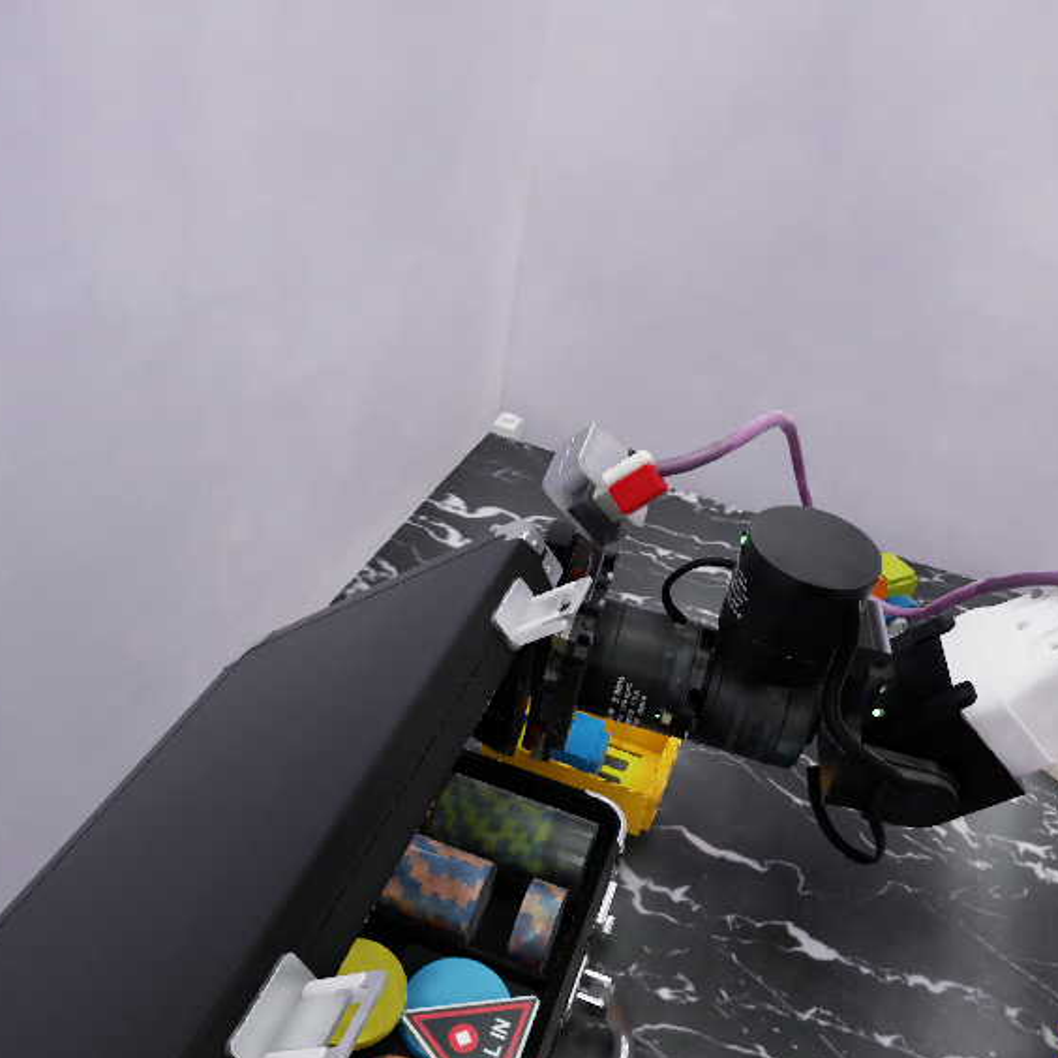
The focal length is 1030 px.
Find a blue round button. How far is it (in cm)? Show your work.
Pixel: (441, 989)
Edge pixels: (407, 986), (498, 976)
Span in the image = √((498 - 407)² + (986 - 976)²) = 92 px
Real span ≈ 4.1 cm
Depth = focal length · real span / span in the image = 1030 · 4.1 / 92 = 45.9 cm
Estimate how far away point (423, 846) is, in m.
0.488
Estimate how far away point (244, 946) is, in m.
0.272
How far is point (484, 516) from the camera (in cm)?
79.2
